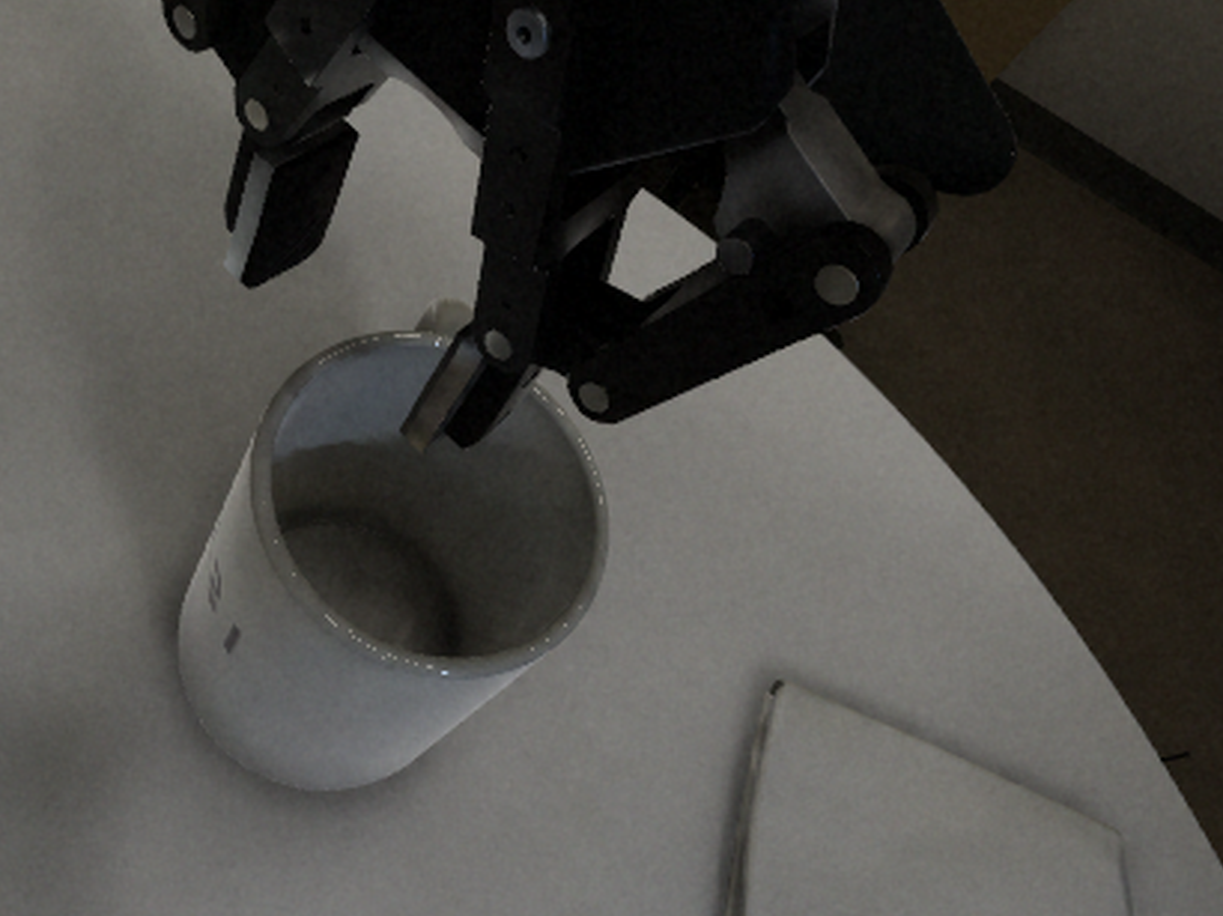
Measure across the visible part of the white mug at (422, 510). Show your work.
Real size ≈ 11.9 cm
Opposite edges: (188, 698), (557, 402)
Apparent size = √((557 - 188)² + (698 - 402)²) = 473 px
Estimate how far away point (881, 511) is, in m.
0.416
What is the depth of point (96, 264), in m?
0.327
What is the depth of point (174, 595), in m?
0.280
